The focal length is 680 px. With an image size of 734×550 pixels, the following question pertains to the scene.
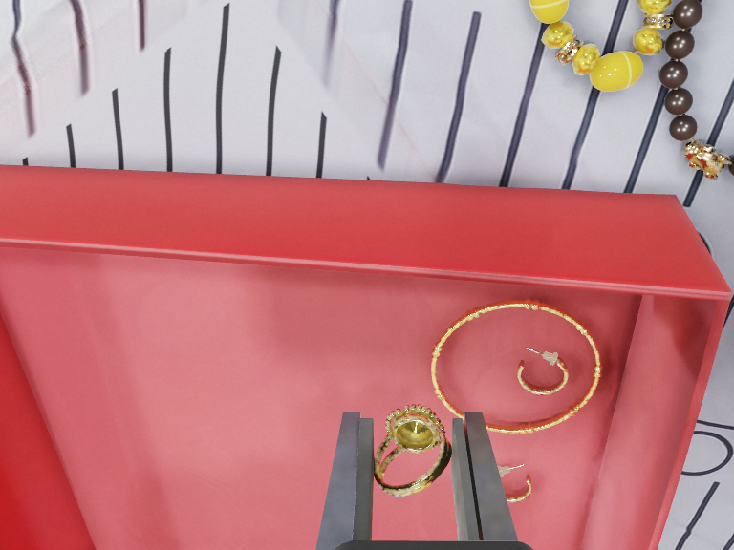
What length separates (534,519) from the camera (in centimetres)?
29.4

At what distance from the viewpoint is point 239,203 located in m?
0.20

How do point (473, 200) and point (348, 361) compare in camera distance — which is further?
point (348, 361)

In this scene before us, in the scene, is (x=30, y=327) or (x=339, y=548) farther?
(x=30, y=327)

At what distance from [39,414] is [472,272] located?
0.22 metres

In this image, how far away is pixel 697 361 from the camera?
179 millimetres

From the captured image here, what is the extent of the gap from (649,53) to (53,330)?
0.759 ft

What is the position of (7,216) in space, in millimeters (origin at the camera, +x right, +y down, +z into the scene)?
(-103, -17, 198)

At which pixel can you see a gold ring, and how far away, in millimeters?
(417, 423), 165 millimeters

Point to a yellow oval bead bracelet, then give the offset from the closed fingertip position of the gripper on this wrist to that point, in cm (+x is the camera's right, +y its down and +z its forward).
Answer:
[626,68], offset (5.9, -9.4, 2.0)

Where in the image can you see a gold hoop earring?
(558, 386)

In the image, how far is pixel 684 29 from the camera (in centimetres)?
17.9

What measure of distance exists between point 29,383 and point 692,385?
251 mm

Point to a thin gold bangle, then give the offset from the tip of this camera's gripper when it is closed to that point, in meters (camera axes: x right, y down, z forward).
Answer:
(501,304), offset (0.035, -0.029, 0.070)

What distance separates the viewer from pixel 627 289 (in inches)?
6.56

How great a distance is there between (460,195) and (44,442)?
8.44 inches

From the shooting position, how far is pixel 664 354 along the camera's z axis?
204mm

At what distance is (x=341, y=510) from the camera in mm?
131

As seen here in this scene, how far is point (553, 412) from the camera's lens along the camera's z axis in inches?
10.18

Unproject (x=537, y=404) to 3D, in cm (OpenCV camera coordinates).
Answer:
(6.5, 5.0, 25.7)

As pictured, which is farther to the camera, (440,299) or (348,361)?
(348,361)
